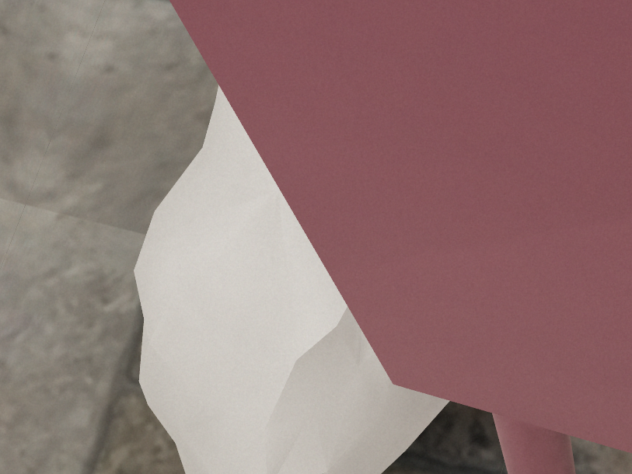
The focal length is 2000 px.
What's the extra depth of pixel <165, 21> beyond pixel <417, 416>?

Roughly 0.24 m.

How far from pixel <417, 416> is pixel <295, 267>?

Roughly 0.12 m.

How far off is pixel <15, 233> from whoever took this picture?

Roughly 1.22 m.

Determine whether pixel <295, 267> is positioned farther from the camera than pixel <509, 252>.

Yes.

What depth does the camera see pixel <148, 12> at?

Roughly 1.26 m.

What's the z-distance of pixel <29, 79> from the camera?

Roughly 1.26 m.

